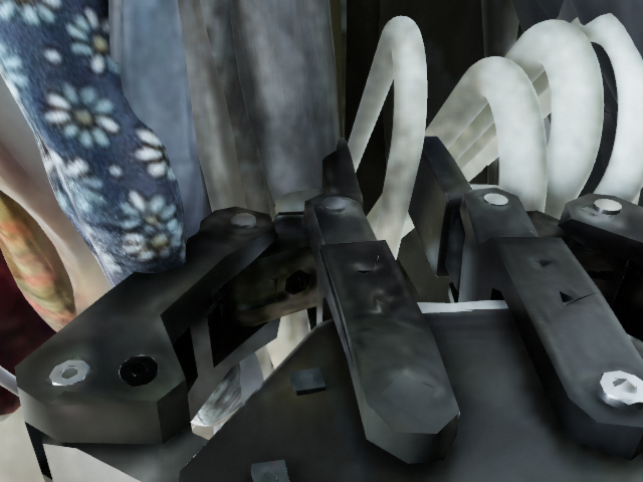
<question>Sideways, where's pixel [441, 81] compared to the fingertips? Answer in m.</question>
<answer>For pixel [441, 81]: 0.060 m right.</answer>
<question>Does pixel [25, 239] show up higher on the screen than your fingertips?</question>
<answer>No.</answer>
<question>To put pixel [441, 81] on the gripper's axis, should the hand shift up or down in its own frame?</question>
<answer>Move the gripper down.</answer>
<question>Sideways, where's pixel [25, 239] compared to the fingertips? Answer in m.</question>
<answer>For pixel [25, 239]: 0.108 m left.</answer>
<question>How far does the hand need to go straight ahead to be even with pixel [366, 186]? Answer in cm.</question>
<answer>Close to 36.4 cm.</answer>
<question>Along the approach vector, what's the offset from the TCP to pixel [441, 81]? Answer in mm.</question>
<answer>That'd be 159 mm.</answer>
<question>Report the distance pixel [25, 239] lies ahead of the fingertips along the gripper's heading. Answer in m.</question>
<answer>0.015 m ahead.</answer>
